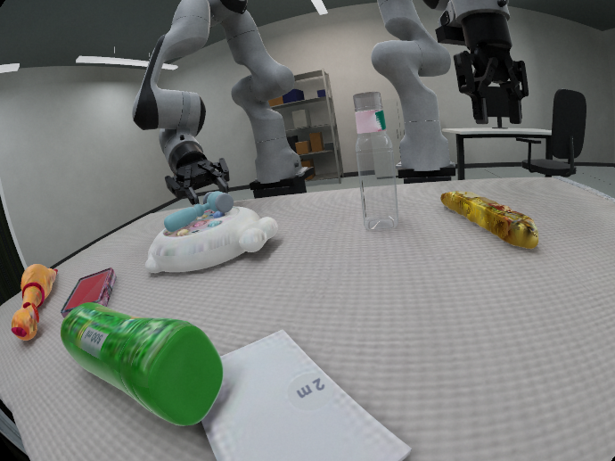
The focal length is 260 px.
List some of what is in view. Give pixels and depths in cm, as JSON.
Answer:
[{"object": "golden snack bag", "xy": [503, 217], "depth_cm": 28.1}, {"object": "orange rubber chicken", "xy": [35, 275], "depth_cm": 30.1}, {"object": "green drink bottle", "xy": [118, 347], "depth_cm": 12.5}, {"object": "blue toy hammer", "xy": [180, 217], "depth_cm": 39.9}, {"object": "clear empty plastic bottle", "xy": [370, 163], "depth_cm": 35.8}]

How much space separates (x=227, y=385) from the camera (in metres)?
0.161

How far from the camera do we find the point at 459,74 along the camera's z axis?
0.891 ft

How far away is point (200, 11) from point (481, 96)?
0.684 metres

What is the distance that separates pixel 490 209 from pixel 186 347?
0.388 meters

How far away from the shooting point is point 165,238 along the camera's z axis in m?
0.376

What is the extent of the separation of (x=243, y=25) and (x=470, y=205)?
2.647ft

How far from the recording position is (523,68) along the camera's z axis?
250mm

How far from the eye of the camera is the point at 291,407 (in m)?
0.140

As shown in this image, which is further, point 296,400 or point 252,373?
point 252,373

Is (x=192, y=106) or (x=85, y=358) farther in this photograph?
(x=192, y=106)

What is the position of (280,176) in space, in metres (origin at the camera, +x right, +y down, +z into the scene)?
(-0.090, -0.176, 0.849)

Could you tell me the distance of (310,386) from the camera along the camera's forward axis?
0.505 ft

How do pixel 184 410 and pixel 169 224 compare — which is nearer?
pixel 184 410

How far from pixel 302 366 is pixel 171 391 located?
0.302ft

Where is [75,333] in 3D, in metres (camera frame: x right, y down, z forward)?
(-0.194, 0.088, 0.146)

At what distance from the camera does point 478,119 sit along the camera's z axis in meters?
0.296

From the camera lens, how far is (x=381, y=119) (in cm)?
34.1
